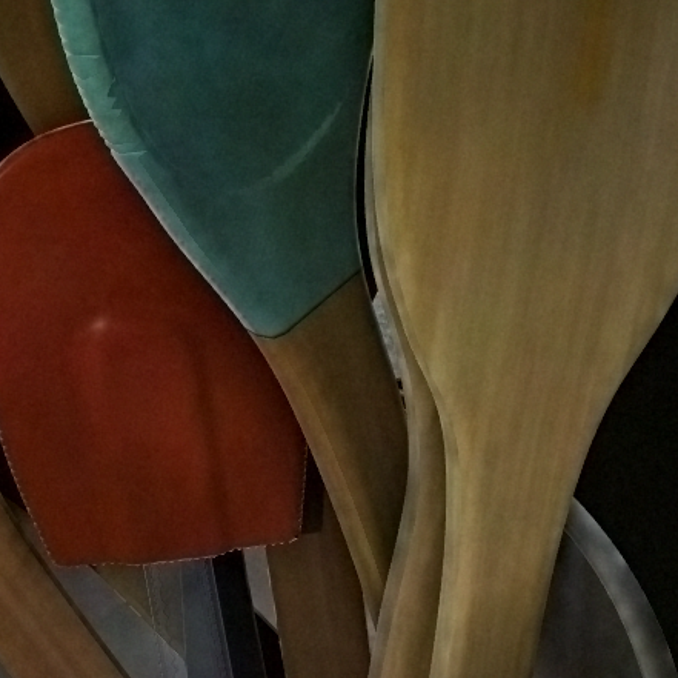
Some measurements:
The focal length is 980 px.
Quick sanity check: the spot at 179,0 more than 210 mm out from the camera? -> No
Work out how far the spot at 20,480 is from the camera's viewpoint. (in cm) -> Maybe 16.9 cm.
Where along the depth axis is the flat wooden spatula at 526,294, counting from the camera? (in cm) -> Roughly 14.0 cm.
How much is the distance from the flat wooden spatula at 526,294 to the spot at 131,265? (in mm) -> The distance is about 61 mm.
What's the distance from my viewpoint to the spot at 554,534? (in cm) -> That's 16.5 cm.
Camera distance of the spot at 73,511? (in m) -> Maybe 0.172 m.
